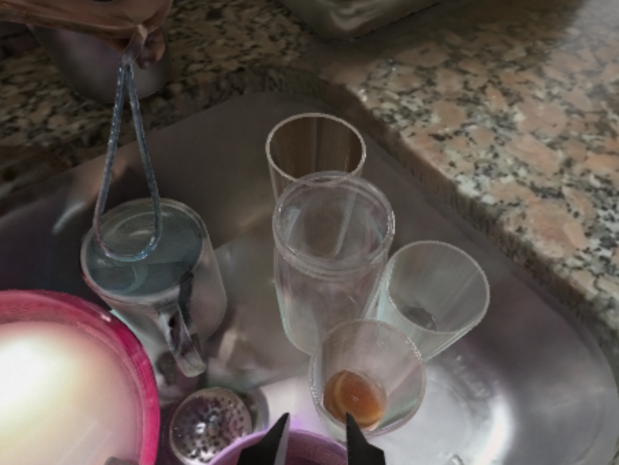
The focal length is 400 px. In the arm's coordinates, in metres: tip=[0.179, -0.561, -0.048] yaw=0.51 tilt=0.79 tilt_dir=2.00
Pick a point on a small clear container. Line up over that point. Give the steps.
Small clear container: at (389, 391)
Spot straight below the gripper: (315, 434)
Error right in the image ≈ 0.052 m
Error up in the image ≈ 0.034 m
Image right, in the arm's axes = (cos(yaw), sin(yaw)) = (cos(0.51), sin(0.51)) = (0.873, 0.488)
Image up, in the arm's axes = (-sin(yaw), cos(yaw)) = (-0.488, 0.873)
Move = error right × image right + error up × image up = 0.052 × (0.873, 0.488) + 0.034 × (-0.488, 0.873) = (0.029, 0.055) m
Target = tip + move = (0.179, -0.561) + (0.029, 0.055) = (0.208, -0.506) m
Length of the move = √(0.029² + 0.055²) = 0.062 m
Lined up before the move (within 0.02 m)? 0.062 ≥ 0.02, so no
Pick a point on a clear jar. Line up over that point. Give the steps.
Clear jar: at (345, 231)
Spot straight below the gripper: (315, 434)
Error right in the image ≈ 0.017 m
Error up in the image ≈ 0.130 m
Image right, in the arm's axes = (cos(yaw), sin(yaw)) = (cos(0.51), sin(0.51)) = (0.873, 0.488)
Image up, in the arm's axes = (-sin(yaw), cos(yaw)) = (-0.488, 0.873)
Move = error right × image right + error up × image up = 0.017 × (0.873, 0.488) + 0.130 × (-0.488, 0.873) = (-0.049, 0.122) m
Target = tip + move = (0.179, -0.561) + (-0.049, 0.122) = (0.130, -0.439) m
Length of the move = √((-0.049)² + 0.122²) = 0.131 m
Lined up before the move (within 0.02 m)? 0.131 ≥ 0.02, so no
